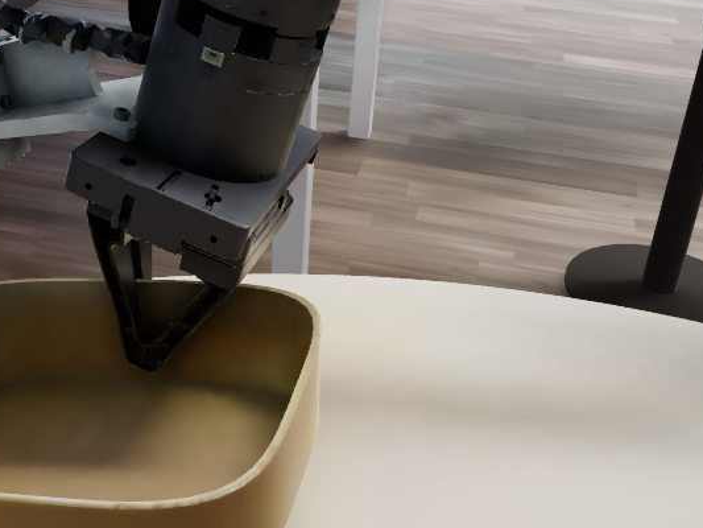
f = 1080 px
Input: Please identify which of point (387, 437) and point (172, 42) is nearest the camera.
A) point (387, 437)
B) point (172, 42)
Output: B
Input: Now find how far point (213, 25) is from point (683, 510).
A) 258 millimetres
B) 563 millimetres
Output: A
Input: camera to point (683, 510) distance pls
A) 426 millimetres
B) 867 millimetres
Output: A
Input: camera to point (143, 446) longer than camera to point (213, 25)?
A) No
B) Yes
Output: B
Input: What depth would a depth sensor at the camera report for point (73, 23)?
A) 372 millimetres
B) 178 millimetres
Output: A
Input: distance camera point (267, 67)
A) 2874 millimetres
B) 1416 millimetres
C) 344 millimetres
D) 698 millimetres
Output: C
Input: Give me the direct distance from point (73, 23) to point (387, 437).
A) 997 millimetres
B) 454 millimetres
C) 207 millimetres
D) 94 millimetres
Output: C
